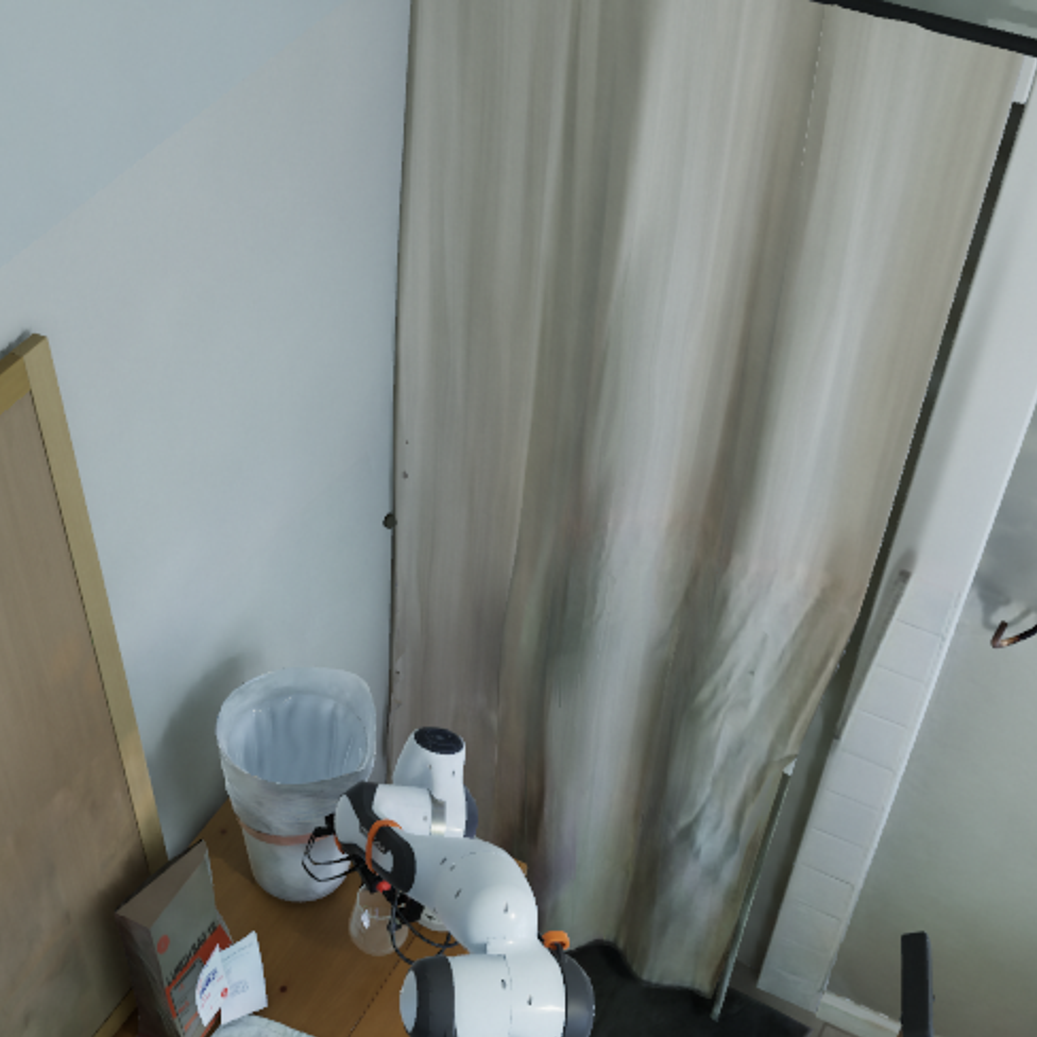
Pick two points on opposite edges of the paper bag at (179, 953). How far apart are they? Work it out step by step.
Physical size ≈ 16.0 cm
Opposite edges: (127, 963), (233, 944)
Size in pixels = √((233 − 127)² + (963 − 944)²) = 108 px
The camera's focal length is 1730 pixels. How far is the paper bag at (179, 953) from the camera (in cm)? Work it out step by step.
Depth = focal length × physical size / size in pixels = 1730 × 16.0 / 108 = 256.3 cm
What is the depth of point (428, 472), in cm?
298.6
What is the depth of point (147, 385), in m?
2.178
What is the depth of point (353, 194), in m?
2.492
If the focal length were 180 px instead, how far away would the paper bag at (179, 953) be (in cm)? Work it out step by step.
Depth = focal length × physical size / size in pixels = 180 × 16.0 / 108 = 26.7 cm
